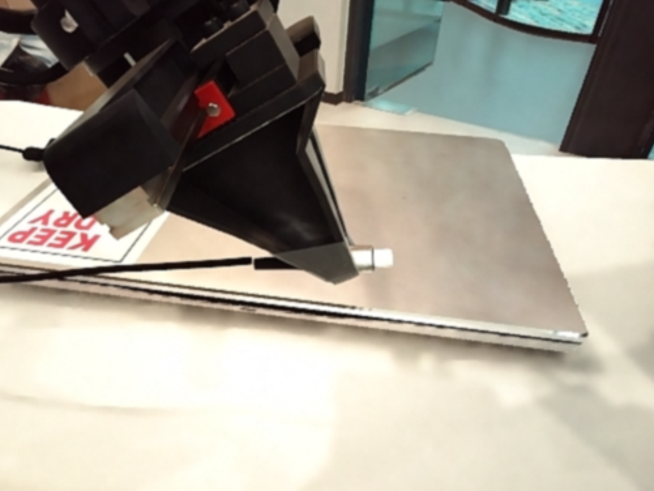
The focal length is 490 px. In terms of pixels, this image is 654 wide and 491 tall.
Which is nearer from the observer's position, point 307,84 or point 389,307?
point 307,84

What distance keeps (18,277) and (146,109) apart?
0.151 meters

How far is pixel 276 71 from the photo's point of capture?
10.7 centimetres

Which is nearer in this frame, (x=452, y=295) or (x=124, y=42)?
(x=124, y=42)

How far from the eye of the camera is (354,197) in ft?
1.058

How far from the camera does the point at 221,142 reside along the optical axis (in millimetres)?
114

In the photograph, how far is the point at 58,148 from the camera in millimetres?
67

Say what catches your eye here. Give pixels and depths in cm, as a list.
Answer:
- black charging cable (246,260): 17.7 cm

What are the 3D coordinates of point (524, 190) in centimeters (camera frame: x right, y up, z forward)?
(13.4, 3.8, 34.4)

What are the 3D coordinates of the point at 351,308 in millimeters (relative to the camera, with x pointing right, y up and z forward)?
(12, -31, 238)

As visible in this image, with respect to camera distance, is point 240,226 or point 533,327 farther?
point 533,327

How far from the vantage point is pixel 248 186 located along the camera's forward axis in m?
0.152

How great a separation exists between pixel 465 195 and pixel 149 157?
0.293 metres

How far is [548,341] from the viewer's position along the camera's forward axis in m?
0.237

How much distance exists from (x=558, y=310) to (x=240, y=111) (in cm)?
19.7

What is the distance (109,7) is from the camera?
9.3cm

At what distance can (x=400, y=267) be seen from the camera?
26.5 cm

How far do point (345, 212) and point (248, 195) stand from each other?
0.158 metres
